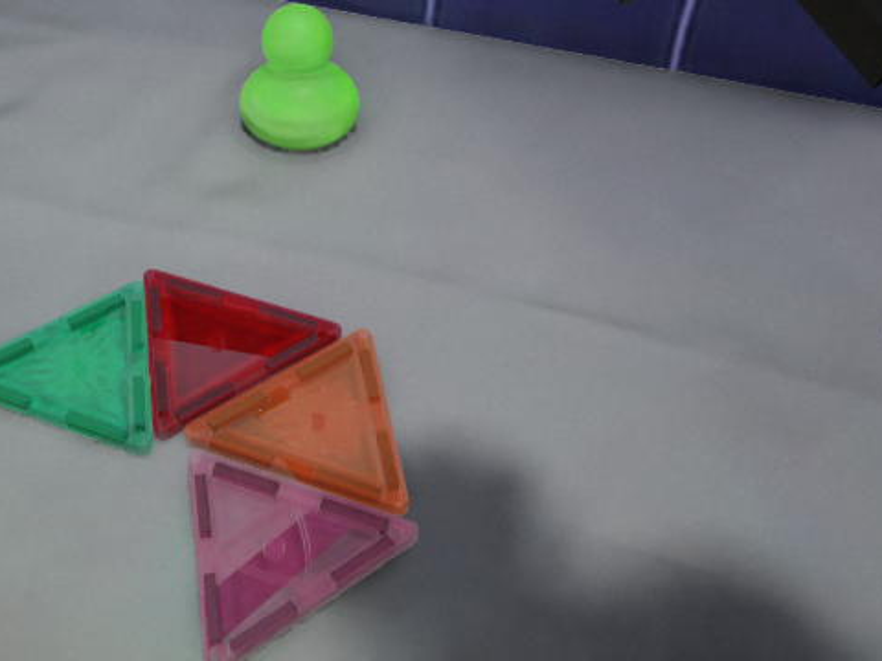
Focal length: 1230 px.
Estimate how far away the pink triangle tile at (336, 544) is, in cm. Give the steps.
Real size ~ 6.3 cm
Endpoints: (194, 557), (416, 538)
Size in pixels = sqrt((416 - 194)**2 + (557 - 538)**2) = 223 px
Depth = focal length * real size / size in pixels = 1230 * 6.3 / 223 = 34.7 cm
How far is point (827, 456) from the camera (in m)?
0.376
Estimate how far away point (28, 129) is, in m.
0.484
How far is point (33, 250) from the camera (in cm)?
43.6
